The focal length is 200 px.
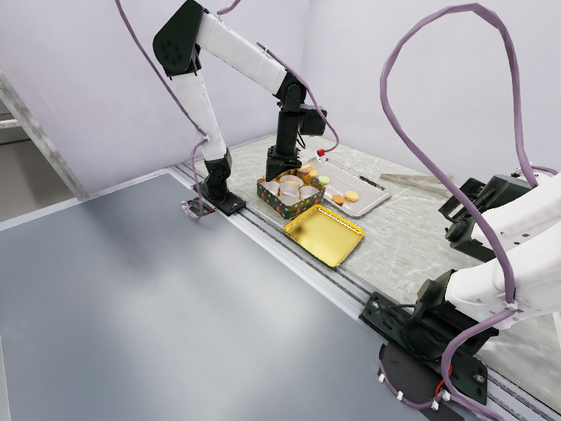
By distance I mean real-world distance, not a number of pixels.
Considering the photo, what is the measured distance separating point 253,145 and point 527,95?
3.238 ft

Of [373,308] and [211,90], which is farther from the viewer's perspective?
[211,90]

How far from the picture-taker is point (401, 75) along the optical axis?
2.615 feet

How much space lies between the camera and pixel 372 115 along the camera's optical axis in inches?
36.48

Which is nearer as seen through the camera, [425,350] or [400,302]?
[425,350]

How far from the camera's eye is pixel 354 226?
1.913ft

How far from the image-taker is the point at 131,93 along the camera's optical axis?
0.59 m

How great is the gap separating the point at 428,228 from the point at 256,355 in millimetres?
606

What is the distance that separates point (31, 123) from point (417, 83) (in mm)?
1208

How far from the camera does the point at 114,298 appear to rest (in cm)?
39.6

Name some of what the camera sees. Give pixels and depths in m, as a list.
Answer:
- tin lid (315,237): 0.554 m
- light grey tray (331,168): 0.864 m

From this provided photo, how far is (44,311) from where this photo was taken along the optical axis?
1.217 feet

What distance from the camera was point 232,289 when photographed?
424 mm

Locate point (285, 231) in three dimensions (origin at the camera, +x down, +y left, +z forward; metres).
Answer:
(0.059, -0.014, 0.561)

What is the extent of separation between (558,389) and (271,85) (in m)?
0.77

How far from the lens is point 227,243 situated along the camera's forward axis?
1.689ft

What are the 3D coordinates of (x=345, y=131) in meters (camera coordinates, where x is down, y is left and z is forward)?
(-0.418, -0.345, 1.039)

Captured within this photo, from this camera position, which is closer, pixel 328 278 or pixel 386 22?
pixel 328 278
